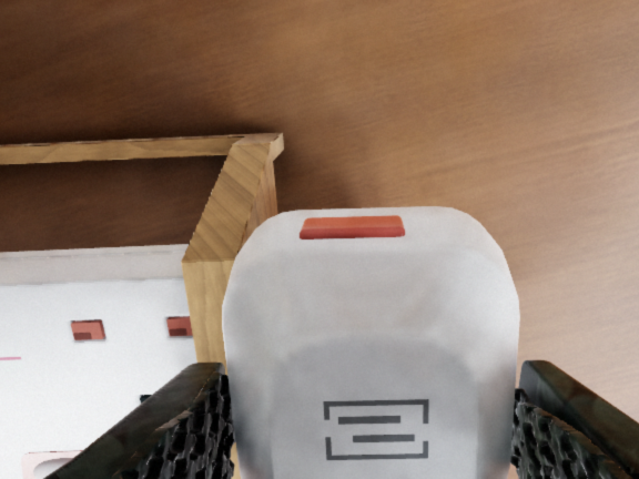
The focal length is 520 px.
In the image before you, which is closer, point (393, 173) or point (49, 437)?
point (49, 437)

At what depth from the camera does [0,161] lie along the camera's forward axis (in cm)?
17.1

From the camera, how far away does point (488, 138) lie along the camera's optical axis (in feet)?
0.53

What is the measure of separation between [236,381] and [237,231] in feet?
0.12

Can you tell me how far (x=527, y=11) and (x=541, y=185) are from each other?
5.4 cm

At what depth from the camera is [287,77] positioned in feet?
0.53

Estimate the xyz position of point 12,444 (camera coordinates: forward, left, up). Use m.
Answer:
(0.137, 0.077, -0.052)

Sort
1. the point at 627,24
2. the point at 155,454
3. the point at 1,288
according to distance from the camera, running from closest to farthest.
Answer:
1. the point at 155,454
2. the point at 1,288
3. the point at 627,24

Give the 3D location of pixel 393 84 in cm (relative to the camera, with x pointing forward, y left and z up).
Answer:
(16.0, -2.3, 4.8)

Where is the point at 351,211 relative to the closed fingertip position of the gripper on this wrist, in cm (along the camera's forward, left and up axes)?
(0.2, 0.4, 3.5)

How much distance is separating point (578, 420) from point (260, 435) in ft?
0.15

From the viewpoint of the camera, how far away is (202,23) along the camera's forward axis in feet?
0.52

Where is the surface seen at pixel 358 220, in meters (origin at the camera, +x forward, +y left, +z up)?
(0.087, -0.007, 0.003)

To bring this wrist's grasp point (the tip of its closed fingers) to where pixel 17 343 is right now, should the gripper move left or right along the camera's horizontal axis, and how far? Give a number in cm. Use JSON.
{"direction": "left", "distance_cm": 8.0}

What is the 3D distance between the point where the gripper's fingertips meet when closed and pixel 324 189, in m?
0.09

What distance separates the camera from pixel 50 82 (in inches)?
6.62

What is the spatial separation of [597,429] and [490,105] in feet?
0.38

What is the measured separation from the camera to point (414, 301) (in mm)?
72

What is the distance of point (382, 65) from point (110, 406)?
12.1cm

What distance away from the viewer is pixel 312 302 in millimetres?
74

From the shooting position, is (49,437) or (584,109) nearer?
(49,437)

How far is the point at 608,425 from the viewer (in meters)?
0.07

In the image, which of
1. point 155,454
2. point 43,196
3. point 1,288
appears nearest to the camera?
point 155,454

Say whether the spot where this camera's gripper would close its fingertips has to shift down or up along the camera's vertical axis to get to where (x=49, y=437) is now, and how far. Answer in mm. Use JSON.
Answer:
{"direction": "down", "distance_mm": 20}

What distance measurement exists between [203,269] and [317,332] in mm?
39

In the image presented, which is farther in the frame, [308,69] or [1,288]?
[308,69]

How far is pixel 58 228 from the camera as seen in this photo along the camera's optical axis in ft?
0.60
